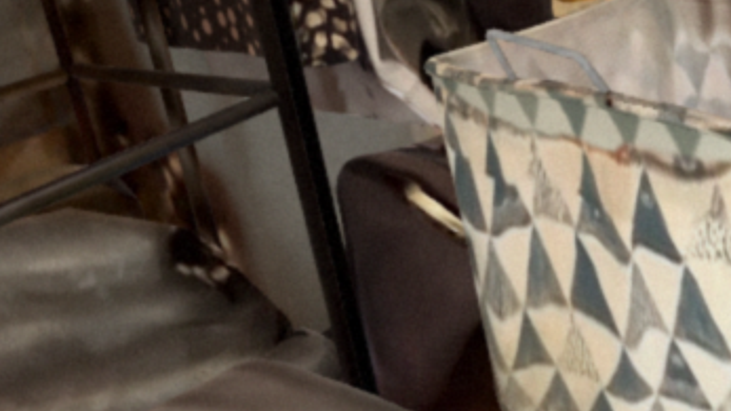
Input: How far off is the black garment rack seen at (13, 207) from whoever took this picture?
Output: Approximately 88.2 centimeters.
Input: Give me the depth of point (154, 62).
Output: Around 125.0 centimeters.
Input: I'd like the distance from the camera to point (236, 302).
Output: 125.5 centimeters from the camera.
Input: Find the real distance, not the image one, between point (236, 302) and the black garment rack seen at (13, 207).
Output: They're about 40.6 centimeters apart.
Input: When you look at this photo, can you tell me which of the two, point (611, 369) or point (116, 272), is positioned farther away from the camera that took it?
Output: Probably point (116, 272).
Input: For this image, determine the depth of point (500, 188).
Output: It's 83.7 centimeters away.
